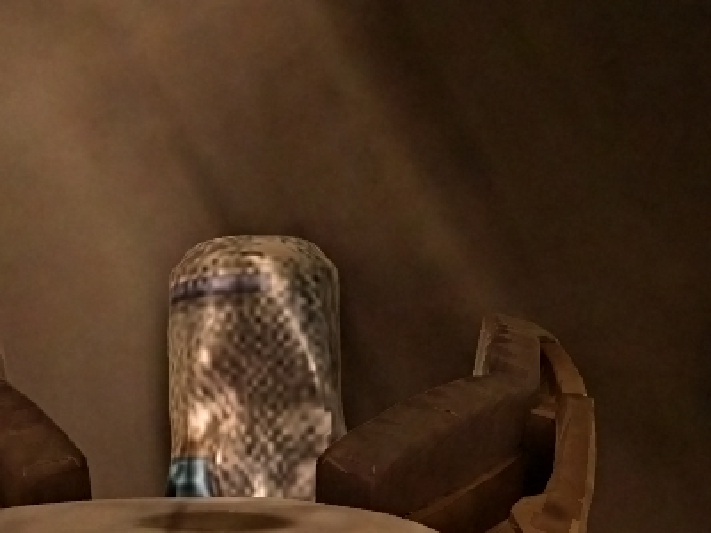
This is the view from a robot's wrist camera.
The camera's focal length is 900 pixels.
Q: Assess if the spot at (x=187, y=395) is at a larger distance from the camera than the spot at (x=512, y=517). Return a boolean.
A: True
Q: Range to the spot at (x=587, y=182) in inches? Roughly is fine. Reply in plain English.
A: Somewhere near 13 inches.
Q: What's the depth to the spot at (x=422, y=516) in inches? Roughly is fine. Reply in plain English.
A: Its depth is about 5 inches.
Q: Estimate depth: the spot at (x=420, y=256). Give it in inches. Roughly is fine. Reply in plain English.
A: Estimated at 12 inches.
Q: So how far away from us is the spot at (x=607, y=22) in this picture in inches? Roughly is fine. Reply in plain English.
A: 14 inches, roughly.
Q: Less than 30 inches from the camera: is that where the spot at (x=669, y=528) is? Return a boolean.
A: True
